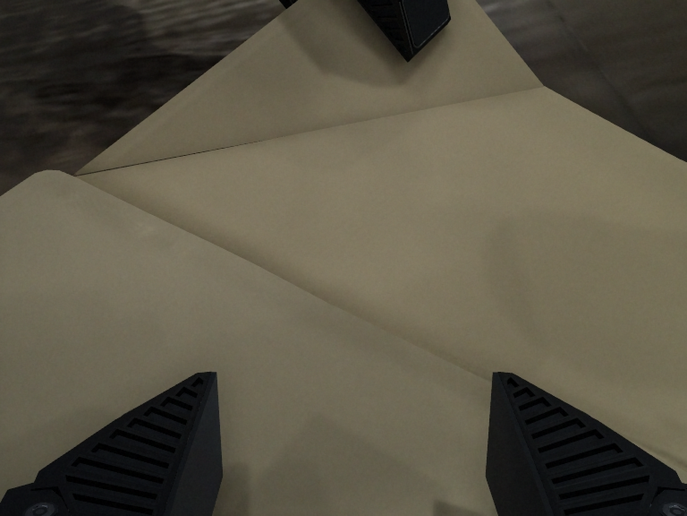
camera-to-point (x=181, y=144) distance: 26.1 cm
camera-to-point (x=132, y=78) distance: 33.7 cm
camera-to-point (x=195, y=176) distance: 25.5 cm
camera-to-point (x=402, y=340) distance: 22.0 cm
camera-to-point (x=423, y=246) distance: 25.1 cm
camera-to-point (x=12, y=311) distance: 20.5 cm
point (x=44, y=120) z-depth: 32.2 cm
